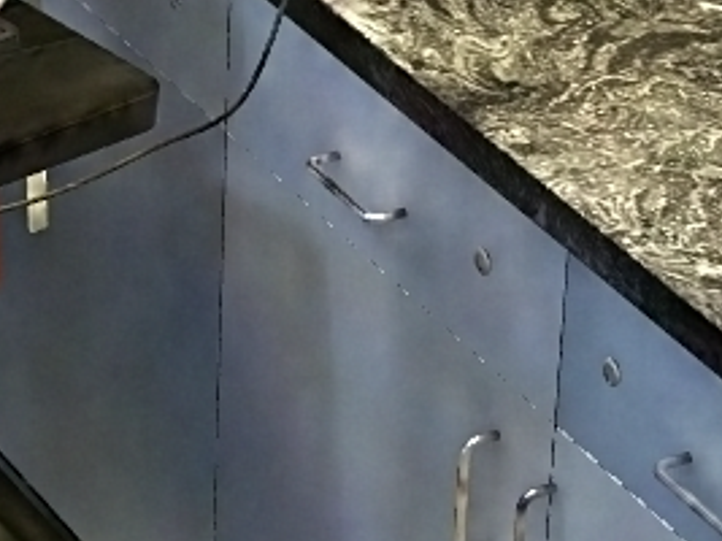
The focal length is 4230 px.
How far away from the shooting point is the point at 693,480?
9.600 ft

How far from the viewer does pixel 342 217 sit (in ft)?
10.854

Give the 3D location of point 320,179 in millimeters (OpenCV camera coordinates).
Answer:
(-31, -70, 3252)

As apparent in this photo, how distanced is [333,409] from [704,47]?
45.0 centimetres

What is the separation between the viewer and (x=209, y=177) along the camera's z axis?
350.4 centimetres

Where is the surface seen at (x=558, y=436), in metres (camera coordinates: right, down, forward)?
(0.144, 0.121, 3.081)

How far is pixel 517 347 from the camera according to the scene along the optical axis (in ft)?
10.187

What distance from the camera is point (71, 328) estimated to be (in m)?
3.829

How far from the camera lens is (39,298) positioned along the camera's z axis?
152.77 inches

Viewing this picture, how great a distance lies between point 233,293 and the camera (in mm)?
3512

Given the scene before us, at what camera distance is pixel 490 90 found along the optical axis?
3.108 m

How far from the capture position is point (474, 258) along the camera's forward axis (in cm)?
312.7

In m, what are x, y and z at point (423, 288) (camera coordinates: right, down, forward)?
(0.047, 0.013, 3.215)
